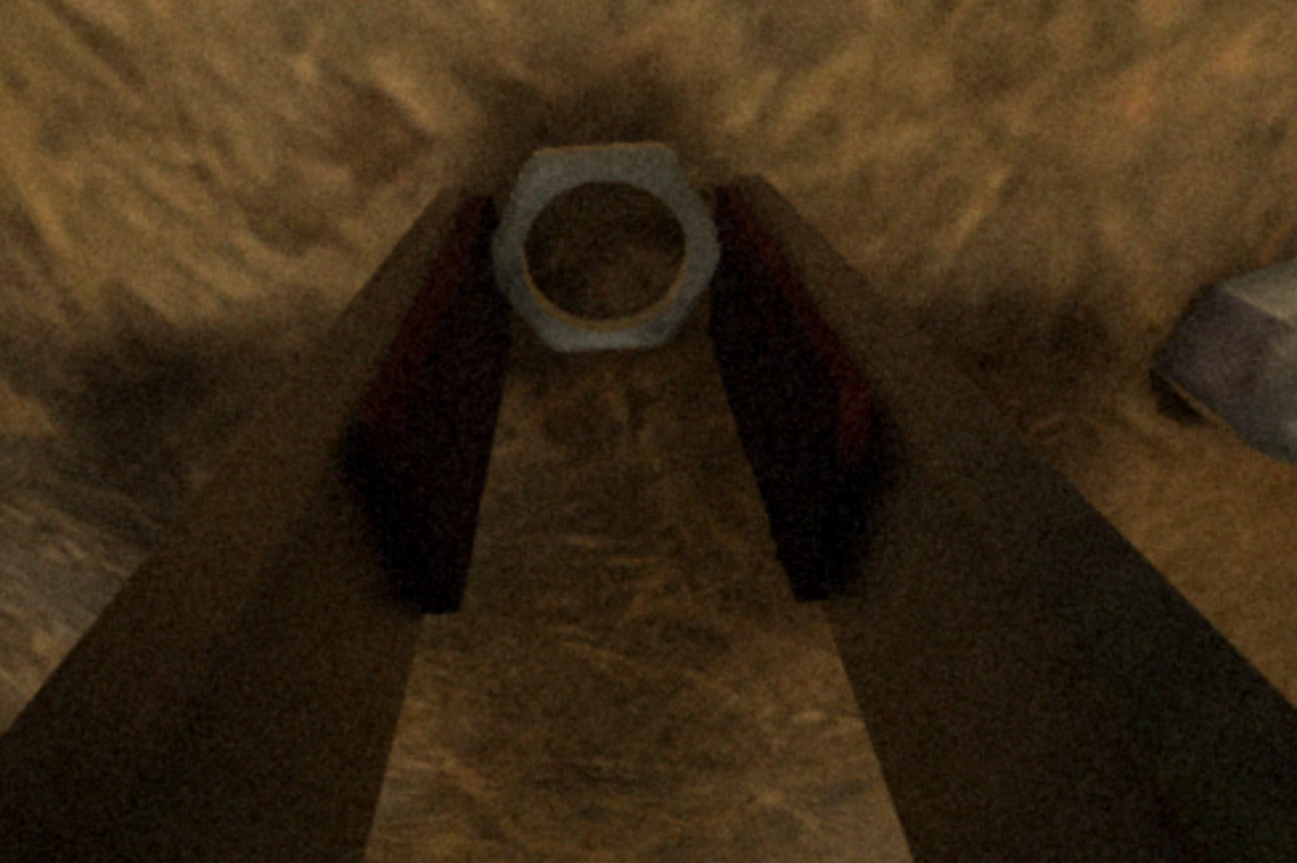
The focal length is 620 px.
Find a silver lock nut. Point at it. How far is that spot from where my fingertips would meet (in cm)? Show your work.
Where the fingertips would meet: pixel (604, 266), depth ≈ 8.0 cm
Silver lock nut: pixel (631, 160), depth ≈ 6.6 cm
Forward = object depth - fingertip depth = 6.6 - 8.0 = -1.4 cm
Right of the fingertips ≈ 0.3 cm
Down from the fingertips ≈ -1.0 cm
Distance = √(forward² + right² + down²) = √((-1.4)² + 0.3² + (-1.0)²) = 1.7 cm
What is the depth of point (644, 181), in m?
0.07
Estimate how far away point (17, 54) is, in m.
0.08
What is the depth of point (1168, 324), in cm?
10.8
